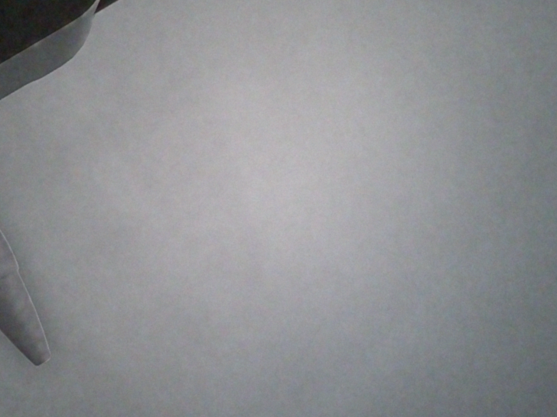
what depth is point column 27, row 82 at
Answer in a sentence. Along the camera's viewing axis, point column 27, row 82 is 462 millimeters out.
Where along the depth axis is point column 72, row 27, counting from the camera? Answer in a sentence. Measured from the camera, point column 72, row 27 is 441 millimeters away.
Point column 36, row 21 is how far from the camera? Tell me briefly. Point column 36, row 21 sits 436 millimeters from the camera.
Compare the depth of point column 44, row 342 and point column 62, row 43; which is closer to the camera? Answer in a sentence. Of the two, point column 44, row 342 and point column 62, row 43, the one nearest the camera is point column 62, row 43.
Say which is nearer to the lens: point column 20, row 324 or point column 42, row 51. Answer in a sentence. Between point column 42, row 51 and point column 20, row 324, the nearer to the camera turns out to be point column 42, row 51.
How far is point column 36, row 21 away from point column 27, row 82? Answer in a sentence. As the crow flies, point column 36, row 21 to point column 27, row 82 is 27 millimeters.
